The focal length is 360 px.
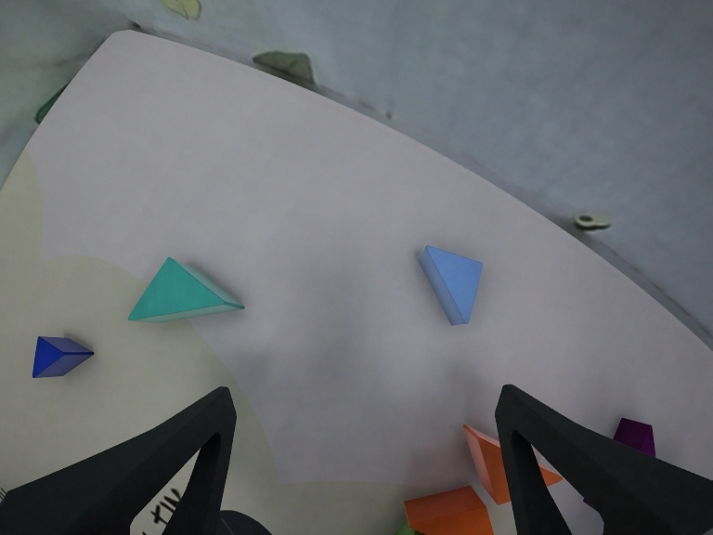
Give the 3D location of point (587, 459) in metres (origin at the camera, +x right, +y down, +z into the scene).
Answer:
(0.047, 0.039, 0.056)

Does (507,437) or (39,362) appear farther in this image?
(39,362)

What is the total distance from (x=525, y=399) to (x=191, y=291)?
0.14 metres

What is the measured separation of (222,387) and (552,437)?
0.09m

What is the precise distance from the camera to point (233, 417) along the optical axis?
106mm

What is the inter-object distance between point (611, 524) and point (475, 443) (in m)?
0.11

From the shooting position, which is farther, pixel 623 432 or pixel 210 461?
pixel 623 432

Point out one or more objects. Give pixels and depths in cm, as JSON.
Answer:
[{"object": "dark blue triangular block", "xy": [58, 354], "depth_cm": 15.0}, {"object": "teal triangular block", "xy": [179, 284], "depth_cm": 15.4}, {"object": "light blue triangular block", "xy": [444, 271], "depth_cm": 15.3}]

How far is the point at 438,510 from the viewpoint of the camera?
0.14 m

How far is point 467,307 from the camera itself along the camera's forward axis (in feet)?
0.49

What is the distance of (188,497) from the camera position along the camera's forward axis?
8.0cm

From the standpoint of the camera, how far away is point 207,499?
81 mm

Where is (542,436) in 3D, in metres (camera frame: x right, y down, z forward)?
(0.046, 0.042, 0.075)

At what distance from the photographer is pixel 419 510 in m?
0.14

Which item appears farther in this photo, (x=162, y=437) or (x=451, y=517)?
(x=451, y=517)

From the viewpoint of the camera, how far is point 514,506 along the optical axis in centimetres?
8.3

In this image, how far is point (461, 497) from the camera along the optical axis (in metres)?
0.15

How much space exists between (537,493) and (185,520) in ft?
0.33
